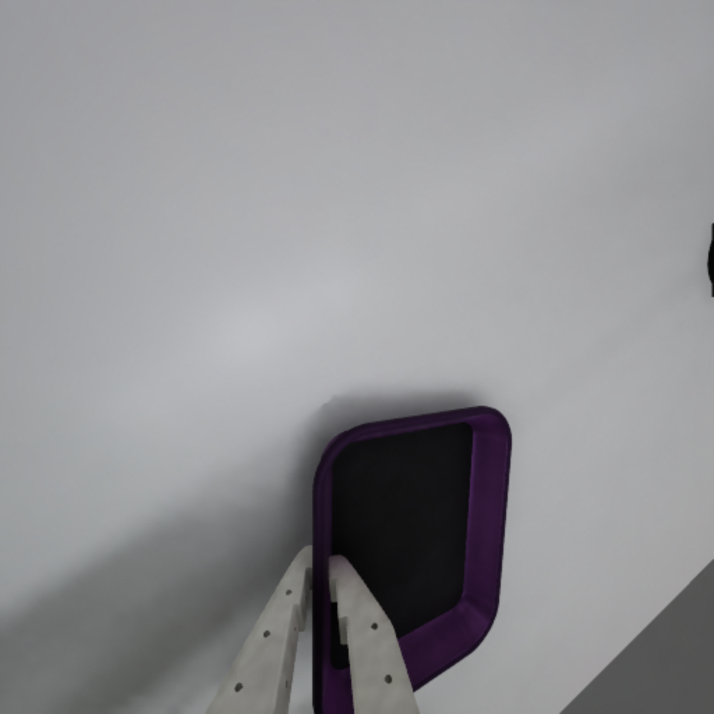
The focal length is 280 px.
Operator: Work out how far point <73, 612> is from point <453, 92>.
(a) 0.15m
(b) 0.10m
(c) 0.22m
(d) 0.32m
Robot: c
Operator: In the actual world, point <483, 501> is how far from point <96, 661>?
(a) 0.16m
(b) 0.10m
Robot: a
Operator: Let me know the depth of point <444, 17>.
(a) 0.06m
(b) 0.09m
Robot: b
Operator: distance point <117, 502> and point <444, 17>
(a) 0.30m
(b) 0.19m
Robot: b
